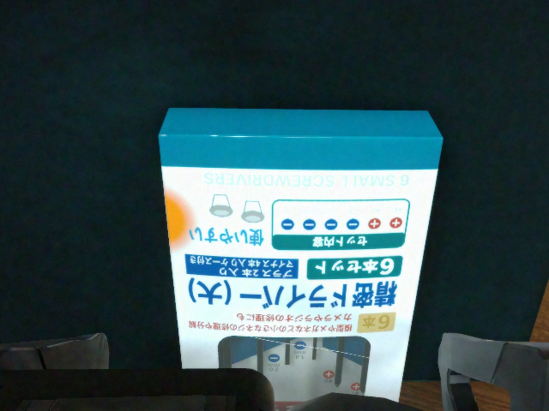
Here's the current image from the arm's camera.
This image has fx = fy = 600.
Prompt: Wrist camera view: which way, up or down, to aim the gripper at pixel (3, 180)?
(A) down (B) up
Response: B

Prompt: How should I move, left or right, to get my gripper in line with pixel (193, 318)?
(A) right (B) left
Response: B

Prompt: Give me the side offset to pixel (518, 144), measured from the fingertips.
(A) left: 7.4 cm (B) right: 7.4 cm
Response: B

